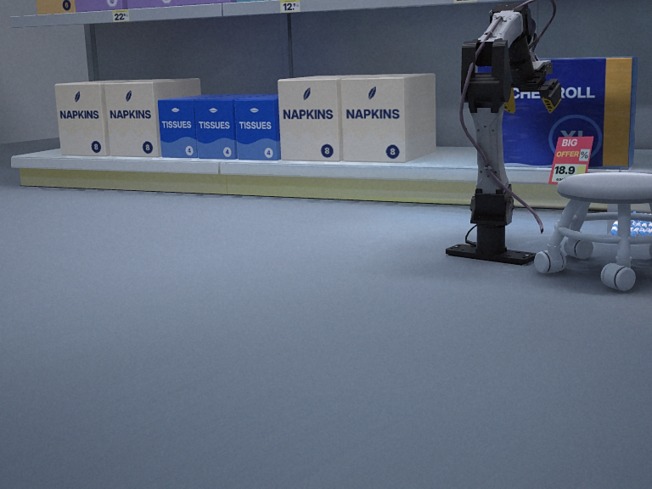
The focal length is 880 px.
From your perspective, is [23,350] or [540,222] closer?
[23,350]

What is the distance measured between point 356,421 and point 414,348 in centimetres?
28.9

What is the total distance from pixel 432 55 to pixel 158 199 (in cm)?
106.2

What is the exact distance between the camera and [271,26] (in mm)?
3306

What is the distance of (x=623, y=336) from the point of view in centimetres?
140.9

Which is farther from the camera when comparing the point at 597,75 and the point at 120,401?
the point at 597,75

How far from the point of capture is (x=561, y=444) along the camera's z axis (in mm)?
1040

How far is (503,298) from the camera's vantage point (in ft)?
5.40

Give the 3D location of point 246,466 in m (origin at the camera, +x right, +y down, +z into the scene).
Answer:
(-0.091, 0.254, 1.013)

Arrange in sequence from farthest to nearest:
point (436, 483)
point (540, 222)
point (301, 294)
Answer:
point (540, 222)
point (301, 294)
point (436, 483)

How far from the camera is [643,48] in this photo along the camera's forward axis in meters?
2.77

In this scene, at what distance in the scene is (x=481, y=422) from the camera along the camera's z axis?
3.636 ft

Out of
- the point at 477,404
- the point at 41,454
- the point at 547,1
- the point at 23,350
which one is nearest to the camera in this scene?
the point at 41,454

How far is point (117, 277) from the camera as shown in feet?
6.25

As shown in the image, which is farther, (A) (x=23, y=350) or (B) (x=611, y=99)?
(B) (x=611, y=99)

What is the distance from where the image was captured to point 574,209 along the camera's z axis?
1.77 metres

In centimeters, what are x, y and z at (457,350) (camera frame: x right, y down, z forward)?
(20.4, 16.4, 137.4)

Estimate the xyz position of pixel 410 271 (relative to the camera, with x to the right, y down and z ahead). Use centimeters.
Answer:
(17.8, 5.7, 186.8)

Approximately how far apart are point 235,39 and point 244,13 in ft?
1.82

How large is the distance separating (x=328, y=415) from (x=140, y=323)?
54.7 cm

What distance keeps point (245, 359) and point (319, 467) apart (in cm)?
38.8

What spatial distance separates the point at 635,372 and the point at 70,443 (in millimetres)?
775

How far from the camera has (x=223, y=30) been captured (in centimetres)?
339.5
